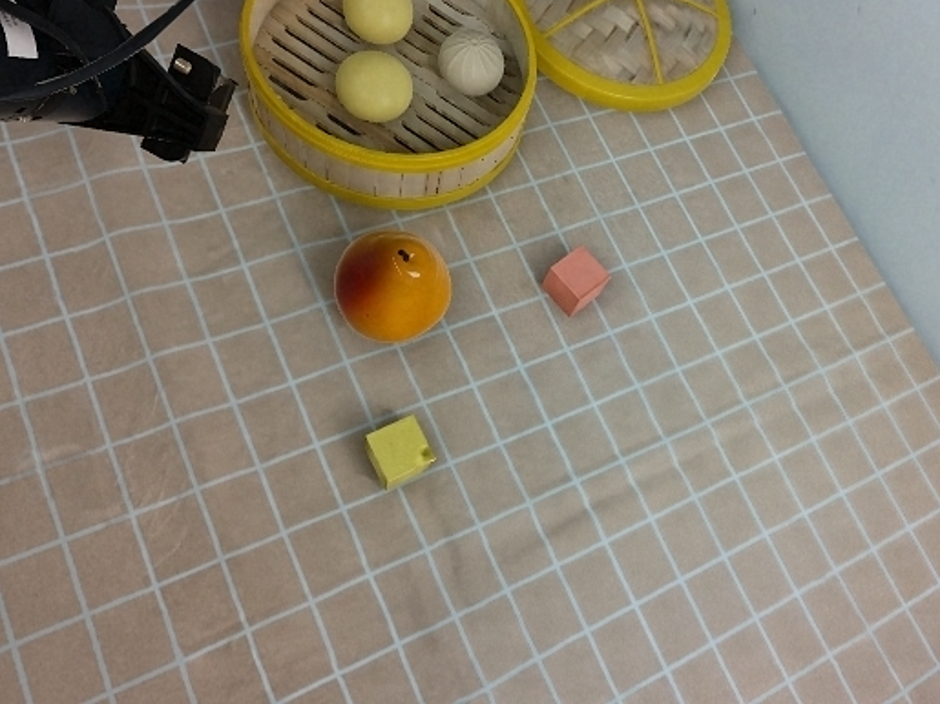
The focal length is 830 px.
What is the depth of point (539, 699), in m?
0.536
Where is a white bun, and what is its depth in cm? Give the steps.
Pixel: (479, 64)
Edge pixels: (447, 38), (496, 87)
Apparent size = sqrt((496 - 447)**2 + (87 - 38)**2) = 69 px
True size ~ 5.2 cm
Depth = focal length * true size / apparent size = 830 * 5.2 / 69 = 62.6 cm
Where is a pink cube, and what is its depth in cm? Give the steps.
Pixel: (577, 290)
Edge pixels: (553, 300), (597, 260)
Apparent size = sqrt((597 - 553)**2 + (300 - 260)**2) = 59 px
True size ~ 4.7 cm
Depth = focal length * true size / apparent size = 830 * 4.7 / 59 = 66.1 cm
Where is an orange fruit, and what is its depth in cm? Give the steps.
Pixel: (400, 307)
Edge pixels: (334, 286), (450, 286)
Apparent size = 450 - 334 = 116 px
True size ~ 7.8 cm
Depth = focal length * true size / apparent size = 830 * 7.8 / 116 = 55.8 cm
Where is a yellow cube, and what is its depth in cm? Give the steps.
Pixel: (393, 442)
Edge pixels: (372, 464), (424, 438)
Apparent size = sqrt((424 - 372)**2 + (464 - 438)**2) = 58 px
True size ~ 4.1 cm
Depth = focal length * true size / apparent size = 830 * 4.1 / 58 = 58.7 cm
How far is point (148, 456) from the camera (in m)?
0.531
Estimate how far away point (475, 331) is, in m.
0.622
